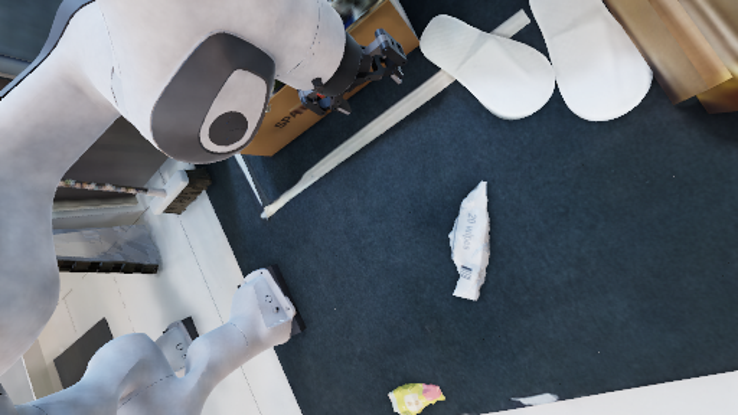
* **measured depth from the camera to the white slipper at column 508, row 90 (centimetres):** 53.0
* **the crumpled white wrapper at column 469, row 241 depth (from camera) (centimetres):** 57.0
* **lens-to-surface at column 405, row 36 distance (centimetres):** 55.1
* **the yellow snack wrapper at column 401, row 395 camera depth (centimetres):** 67.6
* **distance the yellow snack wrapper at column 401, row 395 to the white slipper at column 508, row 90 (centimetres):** 70.4
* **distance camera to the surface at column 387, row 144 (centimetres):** 65.1
